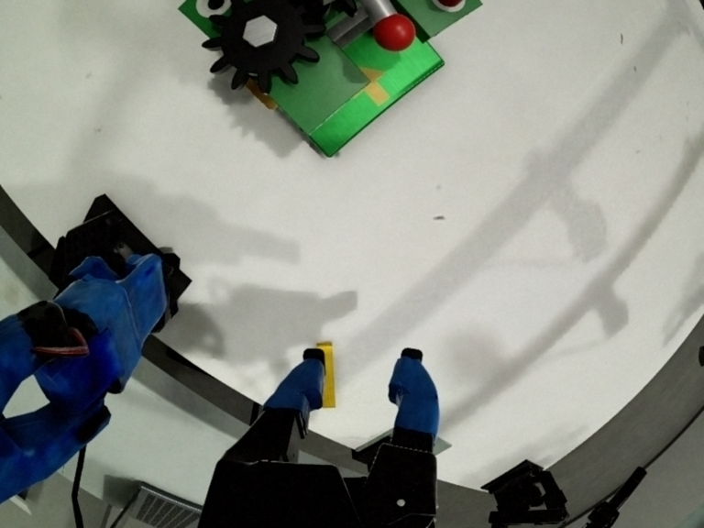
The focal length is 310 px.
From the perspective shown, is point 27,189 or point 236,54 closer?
point 236,54

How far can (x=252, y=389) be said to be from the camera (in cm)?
26.9

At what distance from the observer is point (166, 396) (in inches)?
10.99

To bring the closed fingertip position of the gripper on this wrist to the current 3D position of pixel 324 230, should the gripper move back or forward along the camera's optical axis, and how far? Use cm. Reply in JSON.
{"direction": "forward", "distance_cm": 6.5}

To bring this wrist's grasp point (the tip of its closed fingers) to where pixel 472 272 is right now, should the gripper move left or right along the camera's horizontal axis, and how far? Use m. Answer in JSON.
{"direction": "right", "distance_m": 0.093}

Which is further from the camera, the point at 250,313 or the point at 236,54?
the point at 250,313

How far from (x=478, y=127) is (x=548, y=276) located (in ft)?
0.494

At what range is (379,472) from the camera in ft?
0.234

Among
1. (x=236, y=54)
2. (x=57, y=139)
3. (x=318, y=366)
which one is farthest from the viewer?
(x=57, y=139)

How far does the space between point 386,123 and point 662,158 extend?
0.312 meters

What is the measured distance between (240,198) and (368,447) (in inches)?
11.65

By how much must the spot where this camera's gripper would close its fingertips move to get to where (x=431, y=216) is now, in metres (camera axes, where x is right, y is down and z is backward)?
(0.053, -0.081, -0.067)

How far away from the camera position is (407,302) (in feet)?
0.794

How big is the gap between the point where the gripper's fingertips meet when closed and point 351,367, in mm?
126

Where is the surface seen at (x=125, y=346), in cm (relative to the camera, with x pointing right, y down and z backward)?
(-11.6, 4.2, -12.7)

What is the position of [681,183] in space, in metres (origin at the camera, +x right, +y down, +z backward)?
(0.397, -0.097, -0.216)

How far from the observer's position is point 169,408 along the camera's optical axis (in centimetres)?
27.8

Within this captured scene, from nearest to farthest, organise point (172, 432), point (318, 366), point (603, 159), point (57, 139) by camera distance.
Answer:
point (318, 366) < point (57, 139) < point (603, 159) < point (172, 432)

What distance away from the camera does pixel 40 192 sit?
0.557 ft

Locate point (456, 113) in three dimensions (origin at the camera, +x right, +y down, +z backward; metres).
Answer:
(0.070, -0.100, -0.184)

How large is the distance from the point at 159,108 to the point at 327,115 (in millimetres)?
148

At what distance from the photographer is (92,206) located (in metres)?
0.172

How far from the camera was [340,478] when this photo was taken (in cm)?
7.1

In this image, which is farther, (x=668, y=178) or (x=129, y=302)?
(x=668, y=178)

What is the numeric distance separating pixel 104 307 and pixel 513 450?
52.7 cm

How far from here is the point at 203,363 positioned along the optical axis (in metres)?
0.253

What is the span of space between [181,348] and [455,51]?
31.8 centimetres
